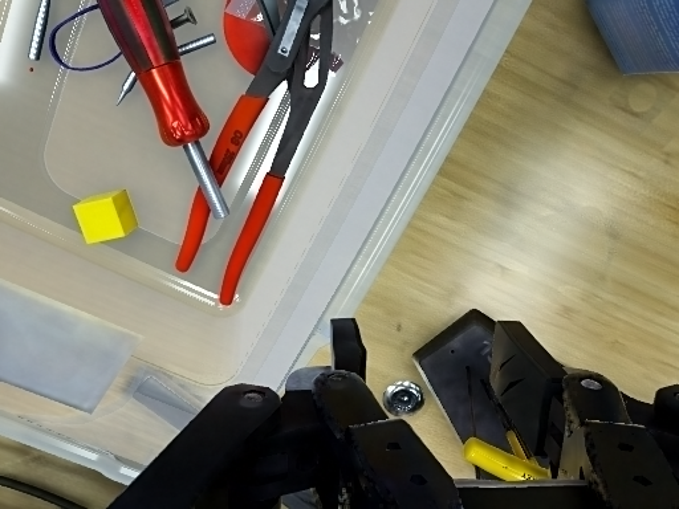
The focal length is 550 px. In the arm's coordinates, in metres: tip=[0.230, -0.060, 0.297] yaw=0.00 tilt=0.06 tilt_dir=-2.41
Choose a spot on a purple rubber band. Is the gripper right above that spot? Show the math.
Purple rubber band: at (52, 37)
Where the gripper would land: (380, 196)
Gap right in the image ≈ -0.197 m
Gap up in the image ≈ 0.090 m
Image right, in the arm's axes = (cos(yaw), sin(yaw)) = (cos(0.00), sin(0.00)) = (1.000, 0.000)
Image up, in the arm's axes = (-sin(yaw), cos(yaw)) = (0.000, 1.000)
Move = gap right × image right + gap up × image up = -0.197 × (1.000, 0.000) + 0.090 × (0.000, 1.000) = (-0.197, 0.090) m
New position = tip + move = (0.230, -0.060) + (-0.197, 0.090) = (0.033, 0.030) m
Distance to move = √((-0.197)² + 0.090²) = 0.217 m
Lined up (within 0.02 m)? 0.217 ≥ 0.02, so no
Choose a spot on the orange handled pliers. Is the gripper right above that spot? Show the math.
Orange handled pliers: at (277, 57)
Where the gripper would land: (380, 196)
Gap right in the image ≈ -0.064 m
Gap up in the image ≈ 0.083 m
Image right, in the arm's axes = (cos(yaw), sin(yaw)) = (cos(0.00), sin(0.00)) = (1.000, 0.000)
Image up, in the arm's axes = (-sin(yaw), cos(yaw)) = (0.000, 1.000)
Move = gap right × image right + gap up × image up = -0.064 × (1.000, 0.000) + 0.083 × (0.000, 1.000) = (-0.064, 0.083) m
New position = tip + move = (0.230, -0.060) + (-0.064, 0.083) = (0.166, 0.023) m
Distance to move = √((-0.064)² + 0.083²) = 0.105 m
Lined up (within 0.02 m)? 0.105 ≥ 0.02, so no
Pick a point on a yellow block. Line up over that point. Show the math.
Yellow block: at (96, 226)
Where the gripper would land: (380, 196)
Gap right in the image ≈ -0.175 m
Gap up in the image ≈ -0.017 m
Image right, in the arm's axes = (cos(yaw), sin(yaw)) = (cos(0.00), sin(0.00)) = (1.000, 0.000)
Image up, in the arm's axes = (-sin(yaw), cos(yaw)) = (0.000, 1.000)
Move = gap right × image right + gap up × image up = -0.175 × (1.000, 0.000) + (-0.017) × (0.000, 1.000) = (-0.175, -0.017) m
New position = tip + move = (0.230, -0.060) + (-0.175, -0.017) = (0.055, -0.077) m
Distance to move = √((-0.175)² + (-0.017)²) = 0.176 m
Lined up already (within 0.02 m)? 0.176 ≥ 0.02, so no
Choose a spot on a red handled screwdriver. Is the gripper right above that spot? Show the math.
Red handled screwdriver: at (137, 24)
Where the gripper would land: (380, 196)
Gap right in the image ≈ -0.136 m
Gap up in the image ≈ 0.097 m
Image right, in the arm's axes = (cos(yaw), sin(yaw)) = (cos(0.00), sin(0.00)) = (1.000, 0.000)
Image up, in the arm's axes = (-sin(yaw), cos(yaw)) = (0.000, 1.000)
Move = gap right × image right + gap up × image up = -0.136 × (1.000, 0.000) + 0.097 × (0.000, 1.000) = (-0.136, 0.097) m
New position = tip + move = (0.230, -0.060) + (-0.136, 0.097) = (0.094, 0.037) m
Distance to move = √((-0.136)² + 0.097²) = 0.167 m
Lined up (within 0.02 m)? 0.167 ≥ 0.02, so no
